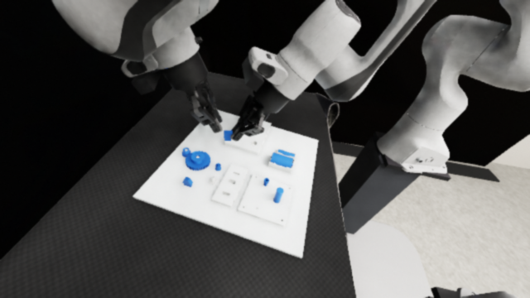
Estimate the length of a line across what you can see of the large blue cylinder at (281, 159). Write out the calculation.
Actual size: about 5.8 cm
Edges: (271, 157), (292, 163)
Size in the image = sqrt((292 - 271)^2 + (163 - 157)^2) = 22 px
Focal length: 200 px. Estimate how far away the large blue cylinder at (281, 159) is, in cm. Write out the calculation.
Depth = focal length * actual size / size in the image = 200 * 5.8 / 22 = 52.7 cm
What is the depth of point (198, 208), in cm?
44.1
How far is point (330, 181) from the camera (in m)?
0.56
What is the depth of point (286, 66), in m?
0.37
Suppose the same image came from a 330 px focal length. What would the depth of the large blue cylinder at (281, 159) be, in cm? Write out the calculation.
Depth = focal length * actual size / size in the image = 330 * 5.8 / 22 = 87.0 cm
